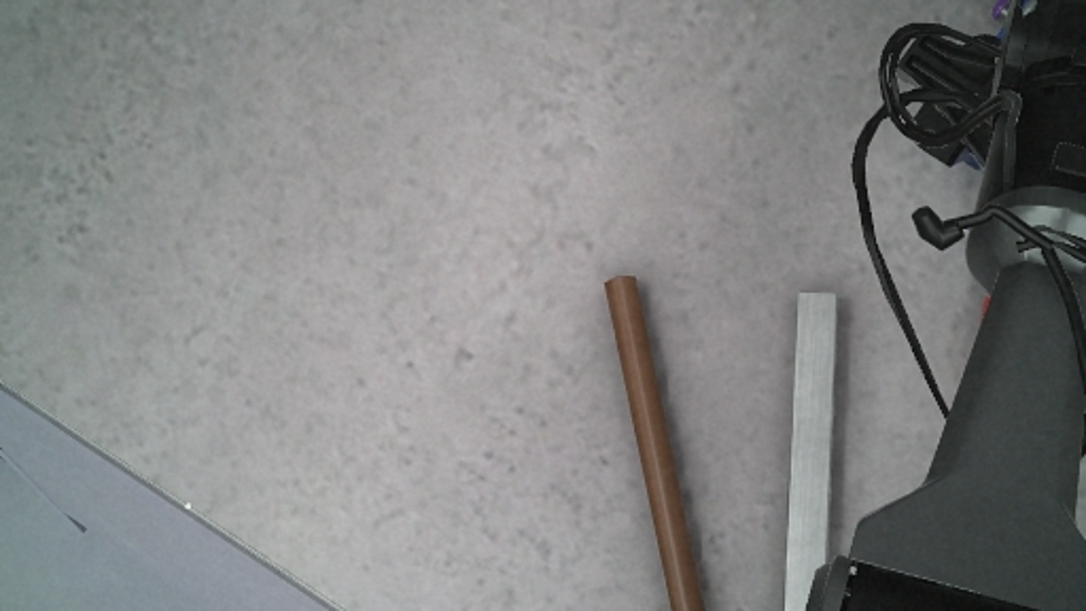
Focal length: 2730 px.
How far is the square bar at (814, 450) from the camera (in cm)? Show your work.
Physical size ≈ 1.8 cm
Endpoints: (789, 450), (831, 451)
Size in the image = √((831 − 789)² + (451 − 450)²) = 42 px
Distance from the camera = focal length × physical size ÷ size in the image = 2730 × 1.8 ÷ 42 = 117.0 cm
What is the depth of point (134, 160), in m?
1.231
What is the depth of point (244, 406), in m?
1.193
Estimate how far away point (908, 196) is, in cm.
120.4
